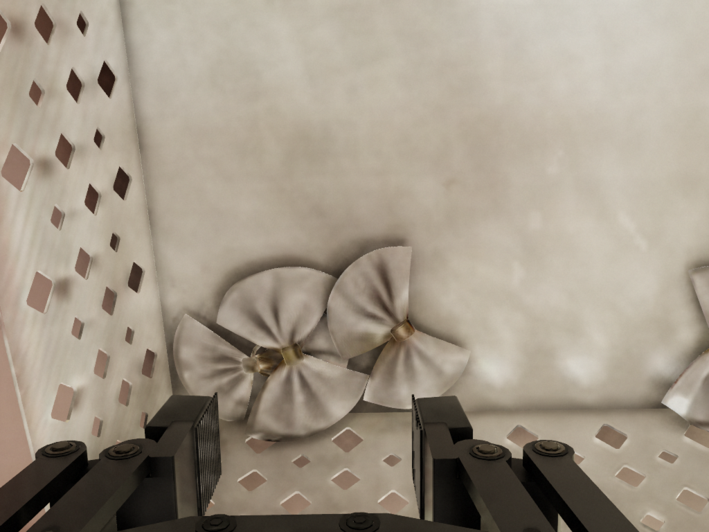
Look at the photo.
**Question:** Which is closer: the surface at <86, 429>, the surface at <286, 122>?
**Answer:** surface at <86, 429>

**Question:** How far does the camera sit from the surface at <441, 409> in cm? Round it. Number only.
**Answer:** 13

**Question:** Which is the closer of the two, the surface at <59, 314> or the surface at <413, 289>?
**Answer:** surface at <59, 314>

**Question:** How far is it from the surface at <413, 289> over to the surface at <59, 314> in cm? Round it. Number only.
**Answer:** 9

